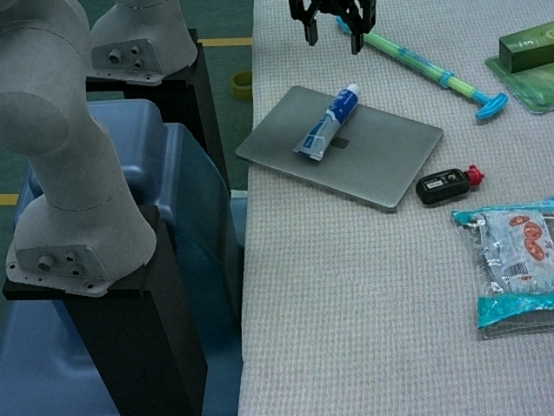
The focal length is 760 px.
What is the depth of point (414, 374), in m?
1.025
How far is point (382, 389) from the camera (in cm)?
101.2
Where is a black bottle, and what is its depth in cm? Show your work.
Pixel: (439, 185)
Endpoints: (416, 194), (468, 177)
Size in the image = sqrt((468 - 416)^2 + (194 - 177)^2) = 55 px
Real size ≈ 8.8 cm
Depth = focal length * real size / size in the image = 760 * 8.8 / 55 = 121.6 cm
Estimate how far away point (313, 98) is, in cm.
139.5
